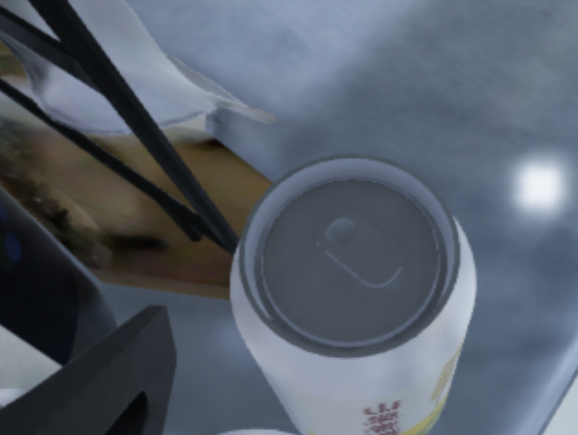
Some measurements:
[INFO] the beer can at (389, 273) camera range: 15.8 cm.
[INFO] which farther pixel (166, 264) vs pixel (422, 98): Pixel (422, 98).
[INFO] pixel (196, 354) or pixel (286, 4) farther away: Pixel (286, 4).
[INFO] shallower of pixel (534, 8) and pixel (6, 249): Pixel (6, 249).
